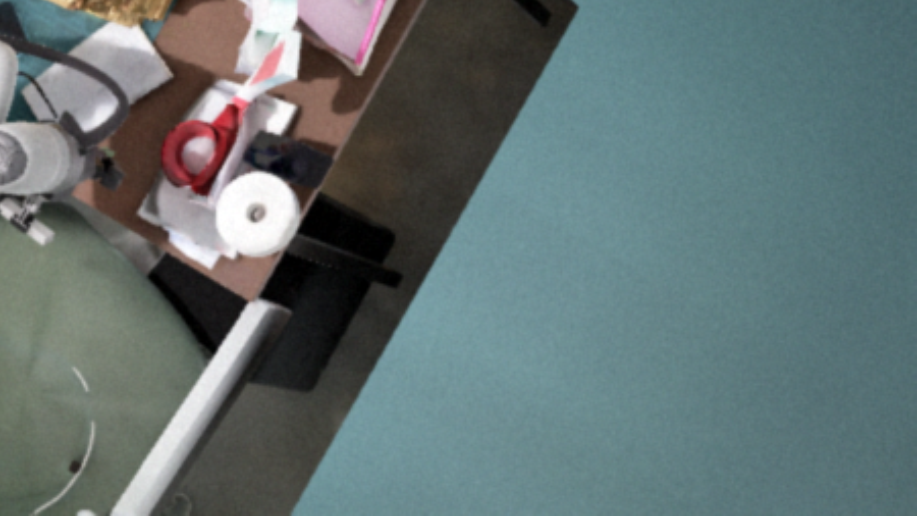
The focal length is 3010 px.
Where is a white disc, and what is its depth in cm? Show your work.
Location: (276, 221)
Opposite edges: (228, 184), (287, 243)
Size in pixels = √((287 − 228)² + (243 − 184)²) = 83 px
Real size ≈ 11.6 cm
Distance from the camera = focal length × real size ÷ size in pixels = 3010 × 11.6 ÷ 83 = 420.7 cm
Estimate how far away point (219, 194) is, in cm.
407.4
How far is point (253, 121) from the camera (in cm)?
408.9
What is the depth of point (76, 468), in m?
4.373
